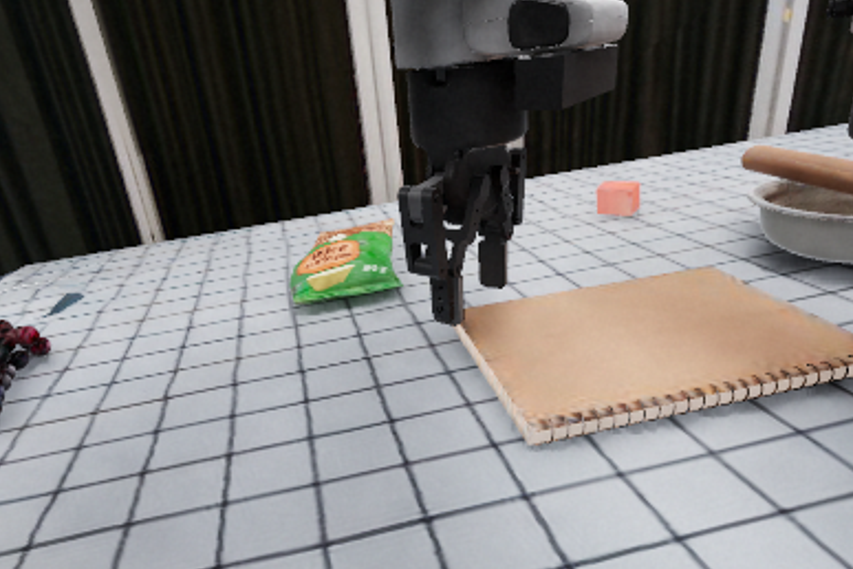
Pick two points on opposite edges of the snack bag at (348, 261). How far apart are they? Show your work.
Physical size ~ 10.3 cm
Endpoints: (291, 273), (391, 253)
Size in pixels = sqrt((391 - 291)**2 + (273 - 253)**2) = 102 px
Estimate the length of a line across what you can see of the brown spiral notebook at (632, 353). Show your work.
Physical size ~ 22.1 cm
Endpoints: (485, 378), (828, 320)
Size in pixels = sqrt((828 - 485)**2 + (378 - 320)**2) = 348 px
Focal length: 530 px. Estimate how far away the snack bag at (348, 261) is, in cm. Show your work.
Depth = focal length * physical size / size in pixels = 530 * 10.3 / 102 = 53.5 cm
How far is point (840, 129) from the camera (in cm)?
86.3
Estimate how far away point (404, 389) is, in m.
0.345
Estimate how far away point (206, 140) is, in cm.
104.2
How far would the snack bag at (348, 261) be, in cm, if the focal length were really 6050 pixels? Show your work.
Depth = focal length * physical size / size in pixels = 6050 * 10.3 / 102 = 610.9 cm
